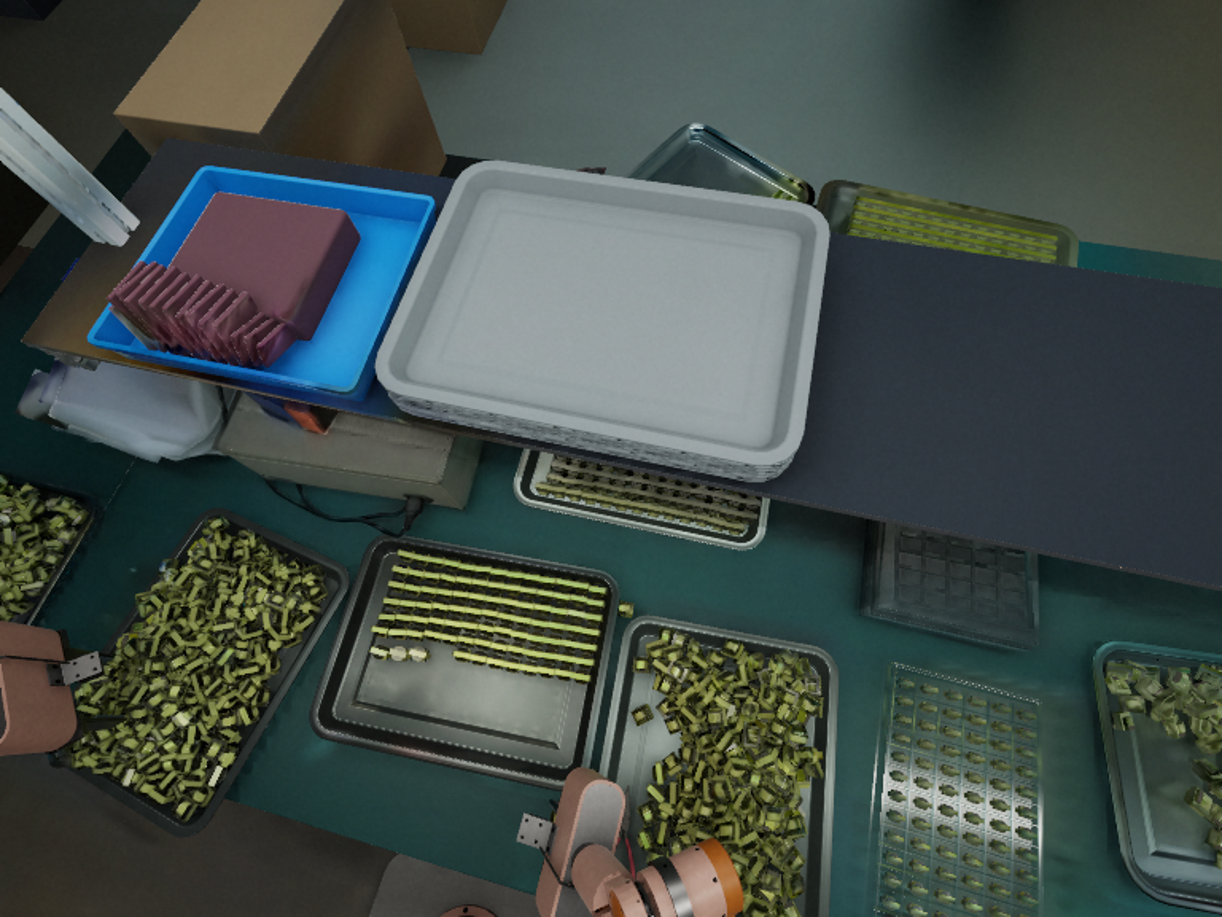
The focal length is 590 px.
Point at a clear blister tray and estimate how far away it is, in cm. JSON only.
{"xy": [880, 827], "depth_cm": 73.9}
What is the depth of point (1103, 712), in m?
0.774
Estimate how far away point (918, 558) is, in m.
0.819
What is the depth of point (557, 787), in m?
0.770
